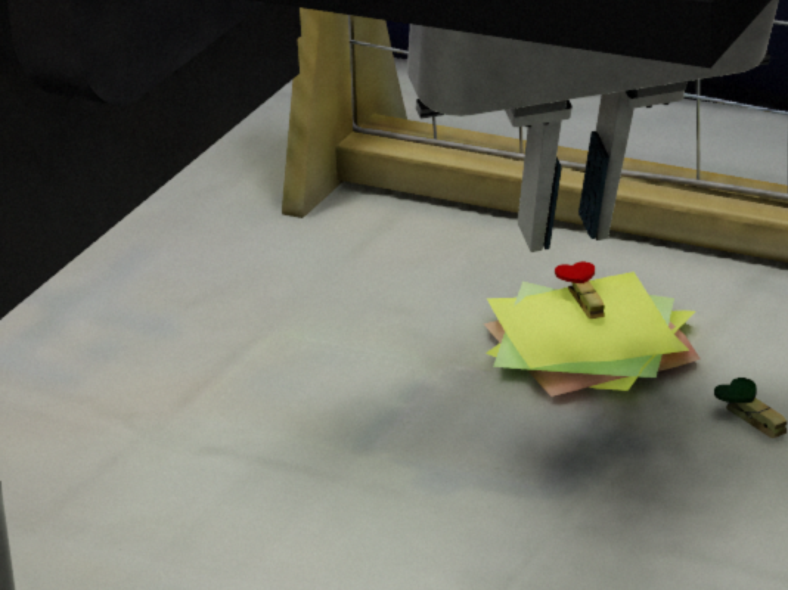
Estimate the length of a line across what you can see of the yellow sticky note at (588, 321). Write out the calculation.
True span ≈ 7.6 cm
Endpoints: (506, 333), (659, 311)
Span in pixels = √((659 - 506)² + (333 - 311)²) = 155 px
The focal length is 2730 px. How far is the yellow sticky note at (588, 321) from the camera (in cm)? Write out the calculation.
Distance from the camera = focal length · true span / span in pixels = 2730 · 7.6 / 155 = 133.9 cm
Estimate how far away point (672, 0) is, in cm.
53.6
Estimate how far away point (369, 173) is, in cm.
145.1
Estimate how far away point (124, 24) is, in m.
0.562
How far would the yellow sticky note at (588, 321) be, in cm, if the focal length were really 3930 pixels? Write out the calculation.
Distance from the camera = focal length · true span / span in pixels = 3930 · 7.6 / 155 = 192.7 cm
